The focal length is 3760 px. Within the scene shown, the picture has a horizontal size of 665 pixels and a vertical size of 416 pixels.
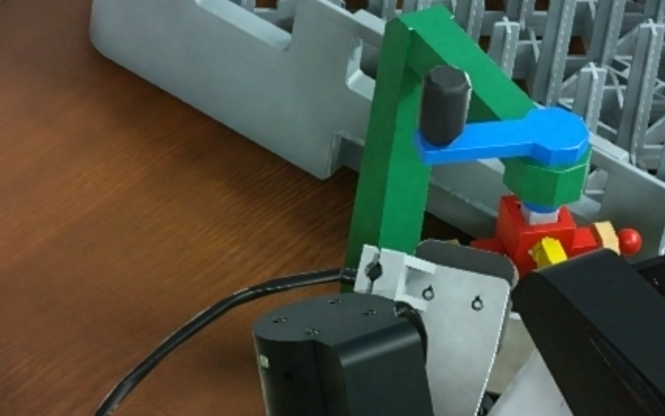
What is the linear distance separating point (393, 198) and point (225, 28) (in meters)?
0.219

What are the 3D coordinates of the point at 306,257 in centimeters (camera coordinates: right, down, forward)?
(-1.3, 2.5, 185.1)

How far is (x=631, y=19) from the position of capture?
6.595 ft

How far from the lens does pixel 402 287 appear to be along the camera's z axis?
1540 mm

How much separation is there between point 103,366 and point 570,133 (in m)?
0.299

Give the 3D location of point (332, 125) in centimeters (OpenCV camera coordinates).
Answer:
(0.0, -4.1, 187.7)

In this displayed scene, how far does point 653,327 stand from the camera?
3.933 feet

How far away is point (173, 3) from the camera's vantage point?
1.909 meters

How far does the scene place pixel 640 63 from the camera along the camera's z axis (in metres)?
1.885

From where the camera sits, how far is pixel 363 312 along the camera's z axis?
1.459m

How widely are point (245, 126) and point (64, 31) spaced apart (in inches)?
4.81

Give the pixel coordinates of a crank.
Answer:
(450,102)

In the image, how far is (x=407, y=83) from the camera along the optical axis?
166.8 cm

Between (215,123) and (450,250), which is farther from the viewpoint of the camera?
(215,123)

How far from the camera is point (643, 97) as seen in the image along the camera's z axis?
1.892 metres

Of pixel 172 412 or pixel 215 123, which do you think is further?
pixel 215 123

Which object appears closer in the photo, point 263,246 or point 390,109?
point 390,109

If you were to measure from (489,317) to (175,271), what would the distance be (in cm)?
32.4
